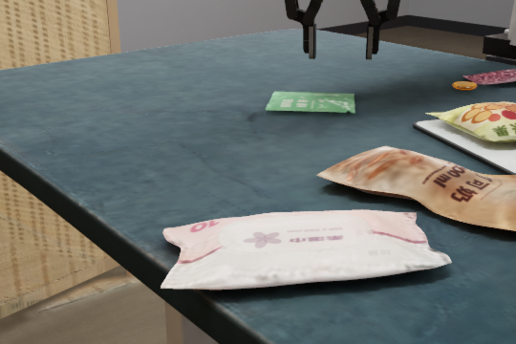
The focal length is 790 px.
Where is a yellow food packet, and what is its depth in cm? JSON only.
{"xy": [480, 117], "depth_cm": 75.7}
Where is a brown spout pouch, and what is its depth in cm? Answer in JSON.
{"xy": [499, 210], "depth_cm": 57.5}
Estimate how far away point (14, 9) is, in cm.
171.9
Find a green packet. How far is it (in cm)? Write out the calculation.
Position in the image: (282, 97)
Edge pixels: (269, 100), (354, 103)
Apparent size = sqrt((354 - 269)^2 + (103 - 100)^2) = 85 px
True size: about 9.9 cm
Distance = focal length * true size / apparent size = 790 * 9.9 / 85 = 92.0 cm
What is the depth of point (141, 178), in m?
0.698
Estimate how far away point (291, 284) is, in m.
0.487
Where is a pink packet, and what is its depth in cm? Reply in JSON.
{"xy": [500, 76], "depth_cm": 102.1}
